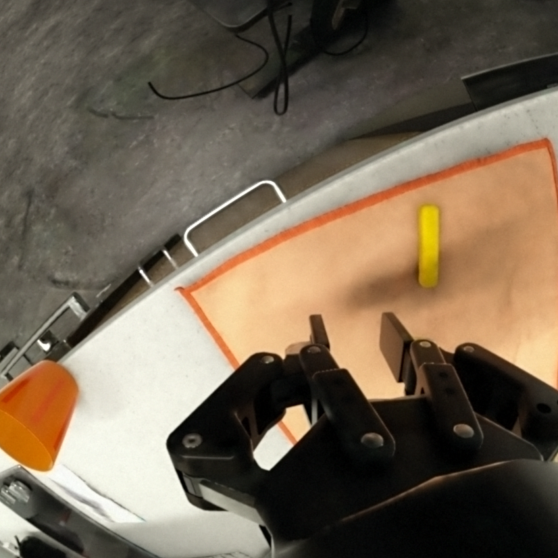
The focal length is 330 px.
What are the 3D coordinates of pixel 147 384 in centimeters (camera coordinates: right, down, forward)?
(-11.0, 8.4, 24.5)

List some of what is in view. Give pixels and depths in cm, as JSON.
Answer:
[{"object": "loose cord", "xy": [274, 32], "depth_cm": 26.9}, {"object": "orange cup", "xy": [43, 397], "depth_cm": 19.8}]

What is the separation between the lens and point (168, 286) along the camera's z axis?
8.32 inches

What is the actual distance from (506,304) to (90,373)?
0.347 metres

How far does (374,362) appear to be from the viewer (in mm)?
229

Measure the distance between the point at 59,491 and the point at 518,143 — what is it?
26.32 inches

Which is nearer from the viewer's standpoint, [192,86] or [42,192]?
[192,86]

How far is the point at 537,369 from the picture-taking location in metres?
0.231

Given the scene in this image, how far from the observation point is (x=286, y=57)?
2.639ft

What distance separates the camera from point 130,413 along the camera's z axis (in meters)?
0.260

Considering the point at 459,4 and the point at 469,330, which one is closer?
the point at 469,330

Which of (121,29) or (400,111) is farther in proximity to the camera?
(121,29)

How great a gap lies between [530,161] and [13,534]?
1314mm

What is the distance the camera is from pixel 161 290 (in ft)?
0.697

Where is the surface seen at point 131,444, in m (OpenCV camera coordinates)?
(-0.154, 0.164, 0.279)

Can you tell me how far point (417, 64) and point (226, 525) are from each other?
1268 mm

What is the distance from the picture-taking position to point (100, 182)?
3.365ft

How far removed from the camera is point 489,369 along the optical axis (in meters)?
0.102
